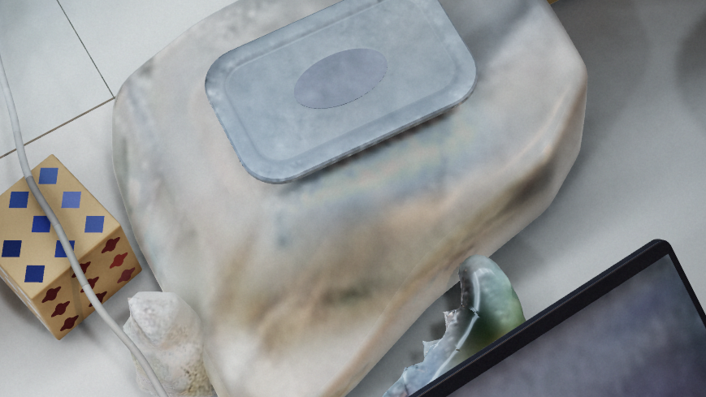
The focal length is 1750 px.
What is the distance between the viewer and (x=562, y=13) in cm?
97.9

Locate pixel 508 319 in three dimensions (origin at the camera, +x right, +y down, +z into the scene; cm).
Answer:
(7.7, 6.0, 86.2)

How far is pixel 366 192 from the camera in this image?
85.9 centimetres

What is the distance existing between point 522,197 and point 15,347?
277mm

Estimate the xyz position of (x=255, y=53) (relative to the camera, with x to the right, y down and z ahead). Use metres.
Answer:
(-0.048, -0.071, 0.853)

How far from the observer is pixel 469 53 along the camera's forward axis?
84.3 centimetres

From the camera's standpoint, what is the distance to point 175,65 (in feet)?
2.989

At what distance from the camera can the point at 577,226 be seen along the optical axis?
3.026ft

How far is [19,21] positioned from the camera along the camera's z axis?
1.005m

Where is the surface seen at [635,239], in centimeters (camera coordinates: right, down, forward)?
(14.8, 2.1, 91.7)

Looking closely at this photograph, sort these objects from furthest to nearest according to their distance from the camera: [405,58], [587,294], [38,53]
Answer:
1. [38,53]
2. [405,58]
3. [587,294]

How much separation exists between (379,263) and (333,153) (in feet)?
0.219

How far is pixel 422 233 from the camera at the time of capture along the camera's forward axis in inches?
33.82

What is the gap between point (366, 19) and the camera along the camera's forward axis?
33.75 inches

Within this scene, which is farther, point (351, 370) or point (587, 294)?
point (351, 370)

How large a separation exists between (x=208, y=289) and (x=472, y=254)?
0.136 m

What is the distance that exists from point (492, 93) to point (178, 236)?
0.177 metres

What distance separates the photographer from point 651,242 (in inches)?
29.49

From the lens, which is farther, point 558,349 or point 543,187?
point 543,187

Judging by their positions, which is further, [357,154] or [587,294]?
[357,154]

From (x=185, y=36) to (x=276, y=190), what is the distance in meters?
0.110

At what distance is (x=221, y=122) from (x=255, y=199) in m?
0.048

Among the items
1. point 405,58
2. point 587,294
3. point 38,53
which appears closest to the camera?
point 587,294
